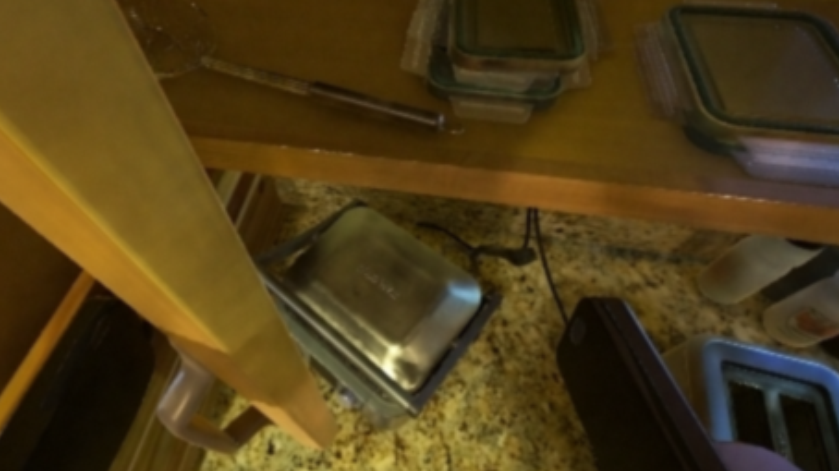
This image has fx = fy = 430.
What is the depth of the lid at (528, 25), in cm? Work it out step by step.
Real span ≈ 16.3 cm
Opposite edges: (423, 20), (609, 30)
Span in pixels = √((609 - 423)² + (30 - 20)²) = 186 px
Distance from the camera = focal length · real span / span in pixels = 430 · 16.3 / 186 = 37.7 cm
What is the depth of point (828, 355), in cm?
72.0
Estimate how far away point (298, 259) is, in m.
0.732
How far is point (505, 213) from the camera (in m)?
0.841
